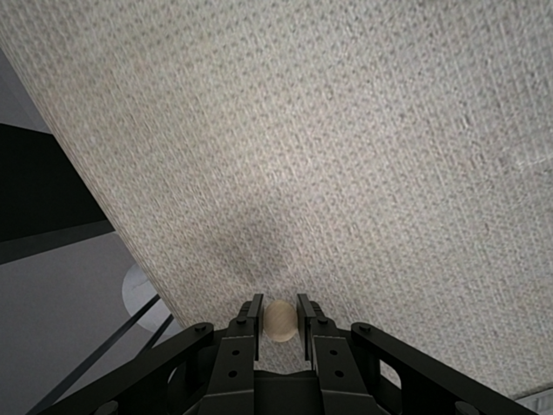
### depth of the point at 280,323
Measure in mm.
124 millimetres

### For my depth test, please say which of the point at 48,201 and the point at 240,329 is the farther object.
the point at 48,201

### How distant is the point at 240,329 from the point at 17,191 in mm?
307 millimetres

### Work out how far the point at 9,126 is from the camera's viewpoint. Measure in mm.
225 millimetres

